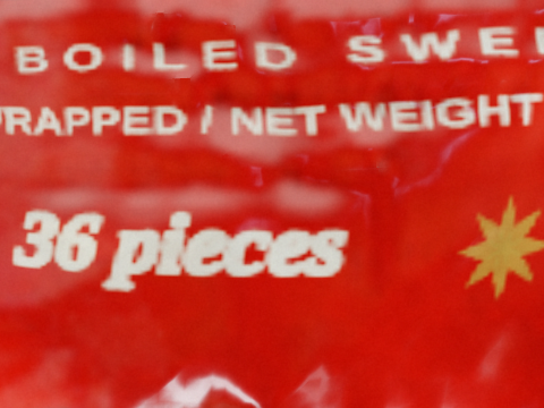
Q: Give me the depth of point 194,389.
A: 0.072m.
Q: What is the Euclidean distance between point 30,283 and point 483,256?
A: 0.039m.
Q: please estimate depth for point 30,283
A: 0.076m.
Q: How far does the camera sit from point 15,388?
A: 0.078m.
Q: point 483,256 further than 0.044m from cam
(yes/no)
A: Yes.
